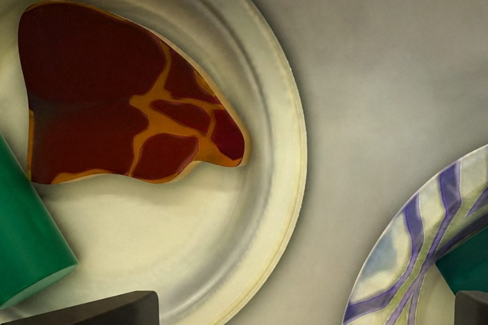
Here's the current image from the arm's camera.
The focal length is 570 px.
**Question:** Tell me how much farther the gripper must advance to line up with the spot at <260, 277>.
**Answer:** I'd say 7.4cm.

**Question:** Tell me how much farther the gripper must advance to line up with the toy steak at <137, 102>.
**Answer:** I'd say 8.7cm.

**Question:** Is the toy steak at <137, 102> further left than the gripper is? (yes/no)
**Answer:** yes

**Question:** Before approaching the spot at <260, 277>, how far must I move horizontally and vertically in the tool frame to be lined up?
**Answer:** Move 1.5cm to the left and 1.4cm down.

